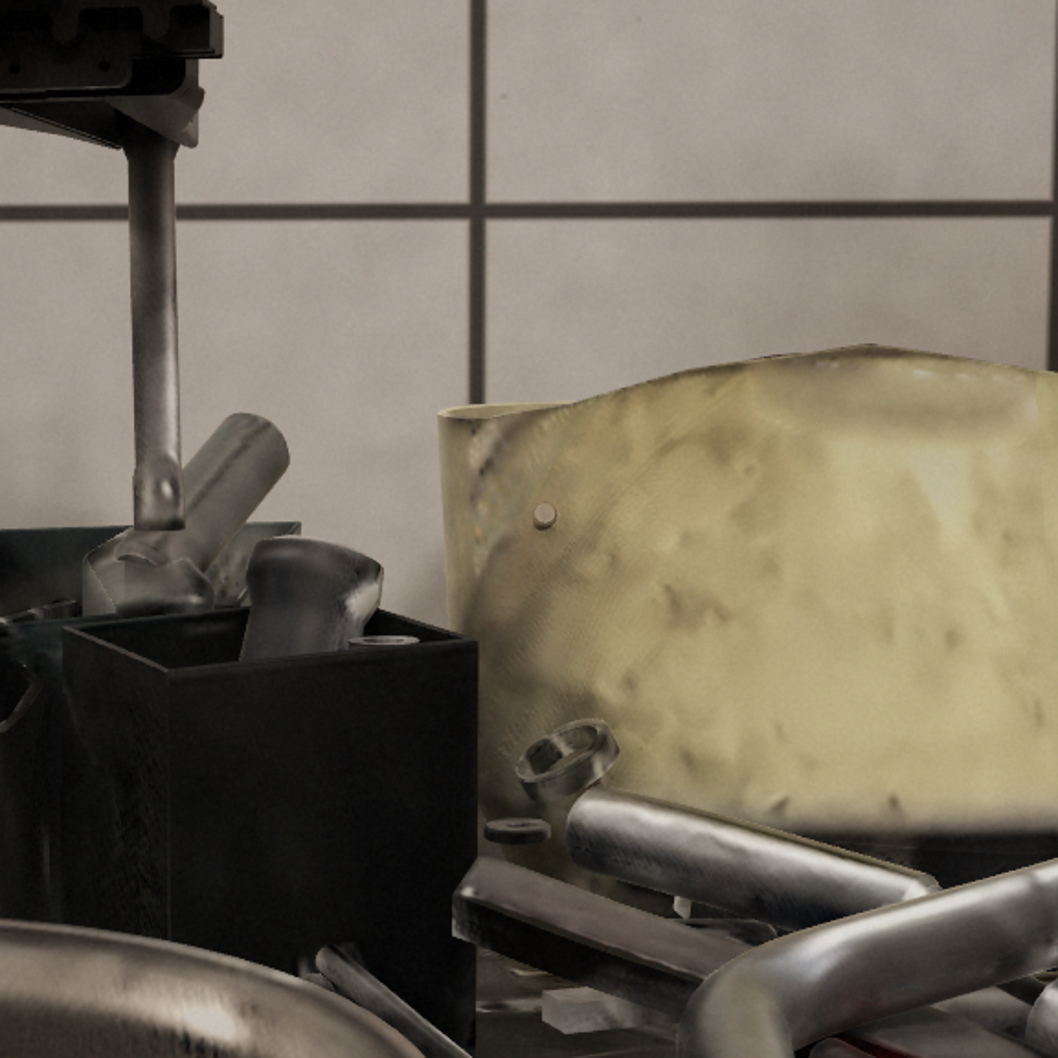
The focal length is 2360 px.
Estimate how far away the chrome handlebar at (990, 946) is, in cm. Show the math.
Actual size ≈ 2.1 cm
Endpoints: (970, 883), (1002, 983)
Size in pixels = √((1002 - 970)² + (983 - 883)²) = 105 px
Depth = focal length · actual size / size in pixels = 2360 · 2.1 / 105 = 47.2 cm
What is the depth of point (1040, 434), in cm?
62.1
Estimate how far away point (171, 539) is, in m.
0.638
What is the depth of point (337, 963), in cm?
54.8
